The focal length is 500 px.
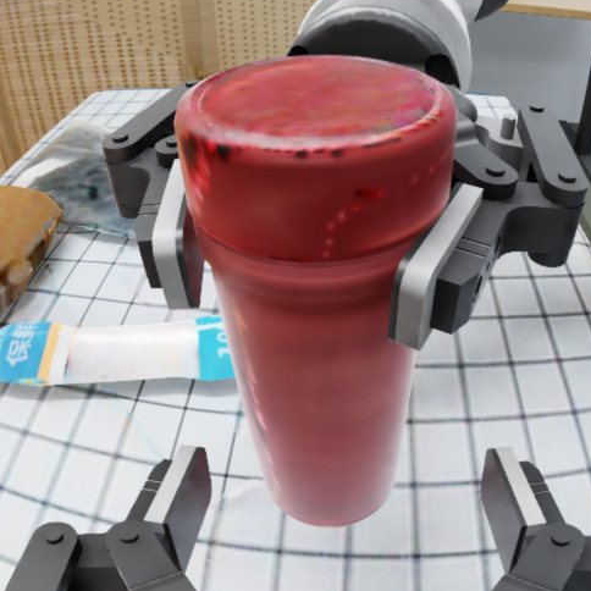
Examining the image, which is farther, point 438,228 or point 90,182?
point 90,182

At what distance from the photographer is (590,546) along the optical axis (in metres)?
0.100

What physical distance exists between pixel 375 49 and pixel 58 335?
0.294 metres

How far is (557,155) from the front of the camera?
119mm

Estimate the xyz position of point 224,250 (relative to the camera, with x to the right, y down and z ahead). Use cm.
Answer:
(-1.5, -0.9, 10.2)

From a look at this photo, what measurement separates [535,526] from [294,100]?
116 mm

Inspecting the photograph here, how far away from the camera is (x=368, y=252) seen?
0.307 ft

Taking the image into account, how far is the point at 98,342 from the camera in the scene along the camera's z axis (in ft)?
1.118

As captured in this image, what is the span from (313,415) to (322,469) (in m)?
0.032

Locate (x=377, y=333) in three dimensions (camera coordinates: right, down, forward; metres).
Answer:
(0.019, 0.009, 0.115)

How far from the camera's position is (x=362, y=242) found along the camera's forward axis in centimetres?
9.2

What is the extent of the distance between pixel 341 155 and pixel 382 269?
0.028 m

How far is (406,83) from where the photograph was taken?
0.101m

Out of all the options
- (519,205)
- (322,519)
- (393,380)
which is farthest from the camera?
(322,519)

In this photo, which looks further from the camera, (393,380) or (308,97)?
(393,380)

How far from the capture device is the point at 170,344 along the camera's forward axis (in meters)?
0.342

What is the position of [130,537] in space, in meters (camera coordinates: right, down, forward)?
(-0.040, 0.060, 0.109)

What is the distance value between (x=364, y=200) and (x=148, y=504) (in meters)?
0.102

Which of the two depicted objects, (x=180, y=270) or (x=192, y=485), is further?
(x=192, y=485)

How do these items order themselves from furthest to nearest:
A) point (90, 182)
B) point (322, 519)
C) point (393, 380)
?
point (90, 182), point (322, 519), point (393, 380)

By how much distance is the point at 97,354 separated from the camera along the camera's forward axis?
1.114 feet

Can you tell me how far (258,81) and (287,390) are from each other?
7.6 centimetres

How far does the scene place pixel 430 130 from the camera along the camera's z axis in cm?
8.5
